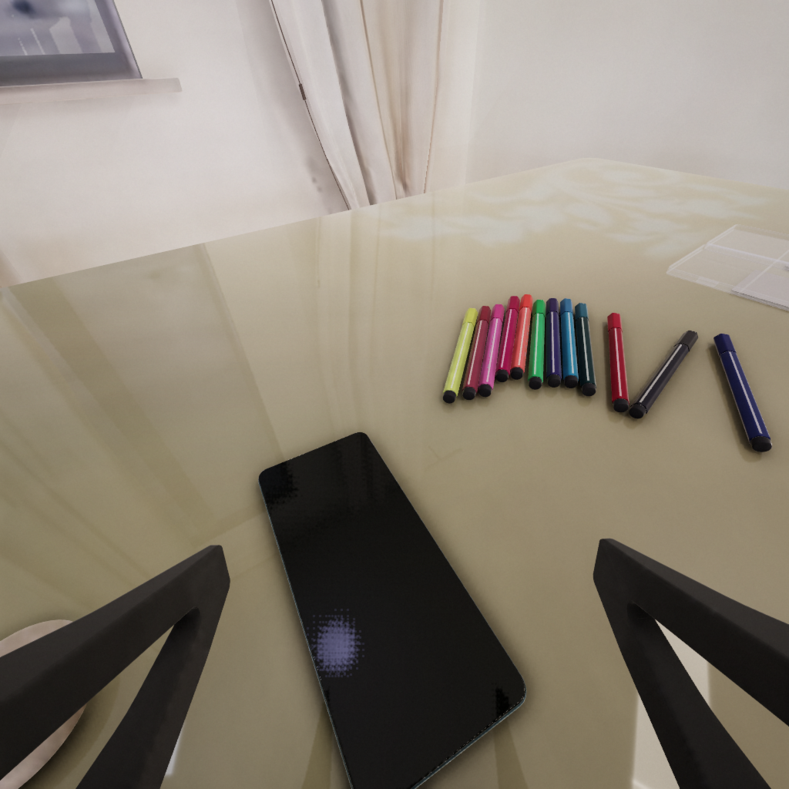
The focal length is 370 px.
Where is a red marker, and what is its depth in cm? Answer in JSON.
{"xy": [616, 366], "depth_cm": 29.3}
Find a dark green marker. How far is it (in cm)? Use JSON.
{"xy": [588, 383], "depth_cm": 28.0}
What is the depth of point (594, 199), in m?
0.65
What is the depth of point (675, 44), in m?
0.89
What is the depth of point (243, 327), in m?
0.38
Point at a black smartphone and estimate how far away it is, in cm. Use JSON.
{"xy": [401, 612], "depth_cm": 17.0}
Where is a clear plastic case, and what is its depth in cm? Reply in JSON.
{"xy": [730, 269], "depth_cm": 42.8}
